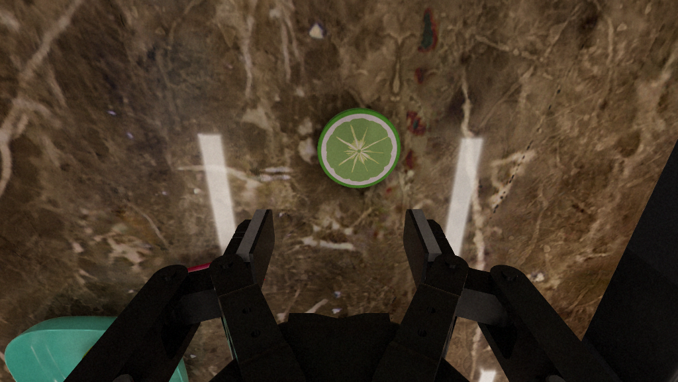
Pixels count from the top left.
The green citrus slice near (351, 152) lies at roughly 20 cm from the camera.
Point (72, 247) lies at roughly 24 cm from the camera.
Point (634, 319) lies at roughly 54 cm from the camera.
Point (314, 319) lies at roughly 10 cm from the camera.
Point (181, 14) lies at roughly 17 cm from the camera.
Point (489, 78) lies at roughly 19 cm from the camera.
